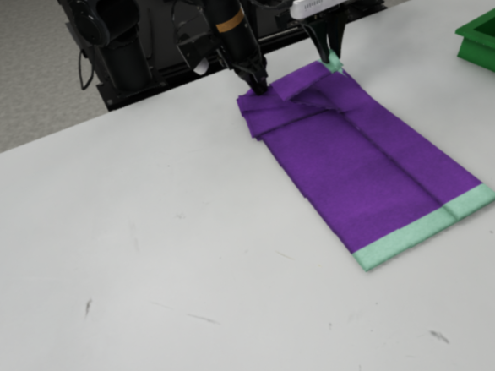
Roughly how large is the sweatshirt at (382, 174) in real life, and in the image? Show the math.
Actual size ≈ 33.0 cm
Opposite edges: (294, 71), (434, 235)
Apparent size = √((434 - 294)² + (235 - 71)²) = 216 px
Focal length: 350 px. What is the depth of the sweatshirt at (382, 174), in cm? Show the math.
Distance from the camera = focal length · actual size / apparent size = 350 · 33.0 / 216 = 53.5 cm
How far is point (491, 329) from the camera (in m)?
0.370
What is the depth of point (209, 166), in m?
0.545
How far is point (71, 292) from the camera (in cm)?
41.5
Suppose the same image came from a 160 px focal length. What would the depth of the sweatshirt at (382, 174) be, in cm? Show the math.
Distance from the camera = focal length · actual size / apparent size = 160 · 33.0 / 216 = 24.4 cm
